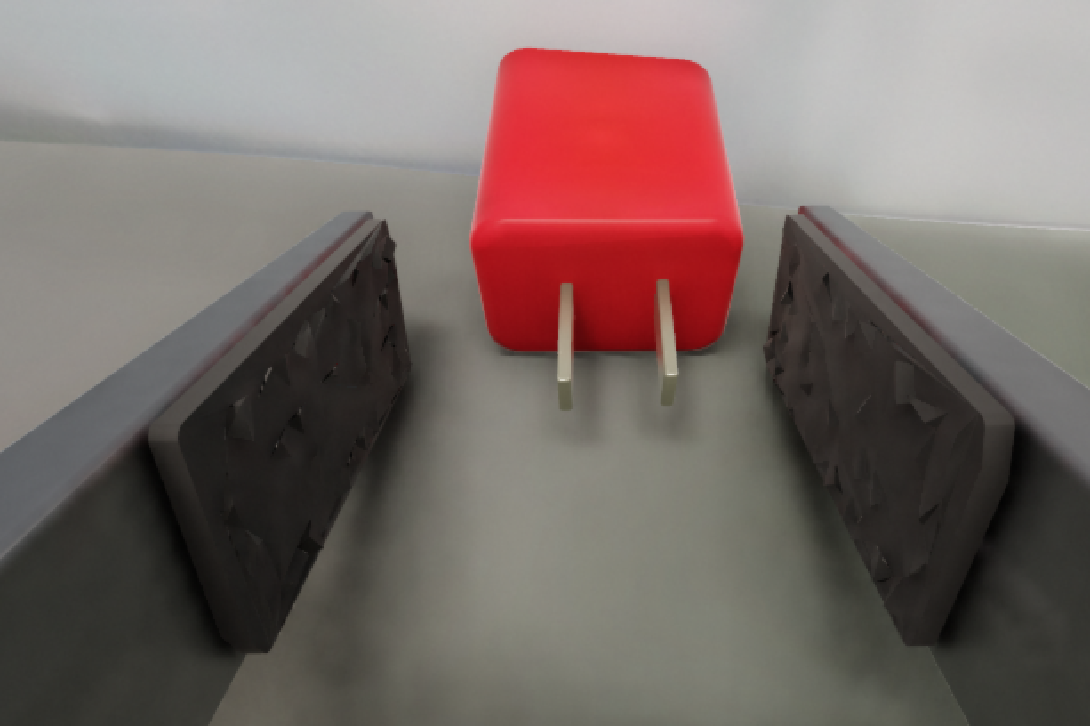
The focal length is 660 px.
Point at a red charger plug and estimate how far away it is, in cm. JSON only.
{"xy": [612, 166], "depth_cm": 8.9}
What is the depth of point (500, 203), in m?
0.084
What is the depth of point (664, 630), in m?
0.078
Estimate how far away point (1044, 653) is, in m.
0.040
